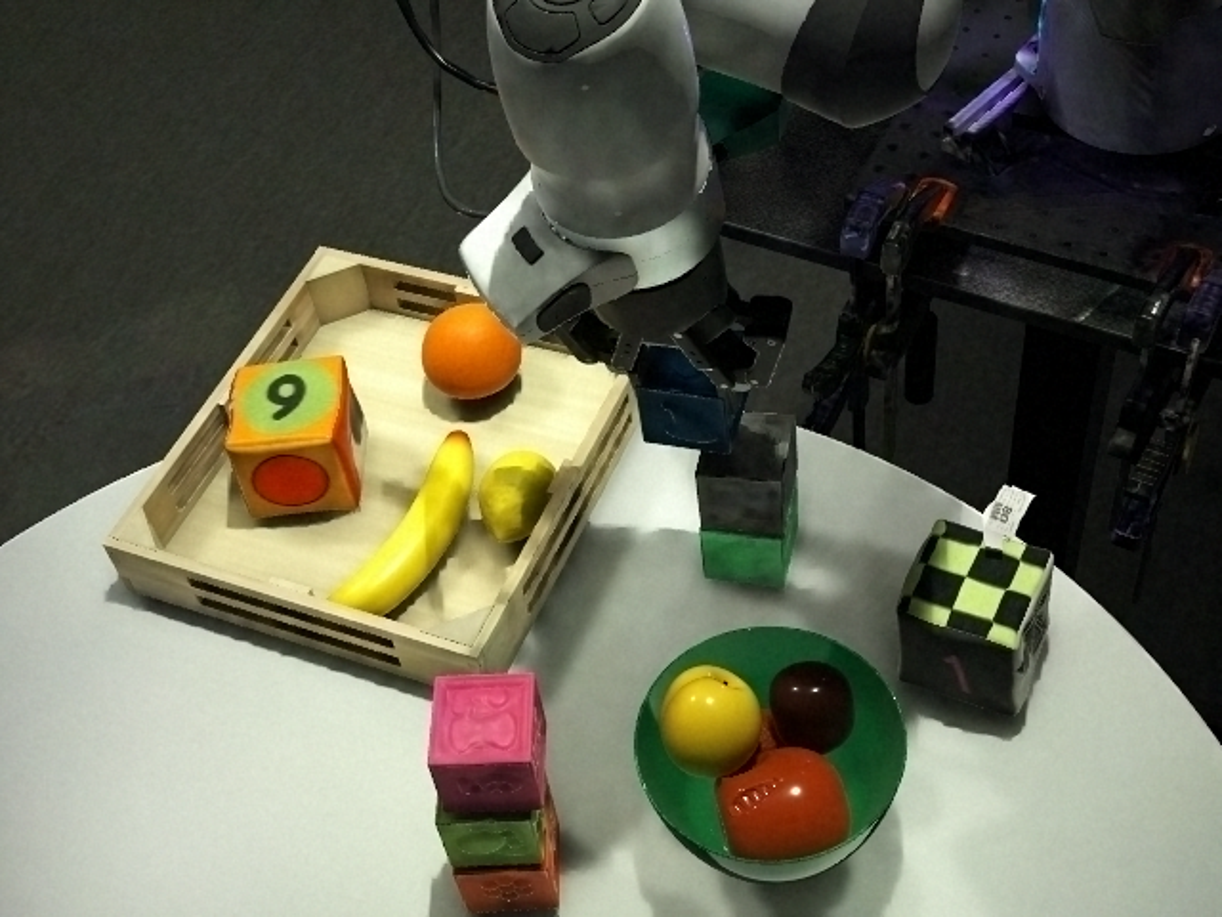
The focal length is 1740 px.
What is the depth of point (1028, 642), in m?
1.028
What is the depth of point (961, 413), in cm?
219.2
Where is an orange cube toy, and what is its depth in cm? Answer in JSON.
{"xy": [317, 449], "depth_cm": 116.2}
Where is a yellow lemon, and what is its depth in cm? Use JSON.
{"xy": [512, 495], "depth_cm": 114.5}
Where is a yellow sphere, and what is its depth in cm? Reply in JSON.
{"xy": [730, 725], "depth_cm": 97.1}
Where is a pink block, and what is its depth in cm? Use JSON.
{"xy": [495, 768], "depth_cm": 90.1}
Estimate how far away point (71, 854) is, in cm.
107.0
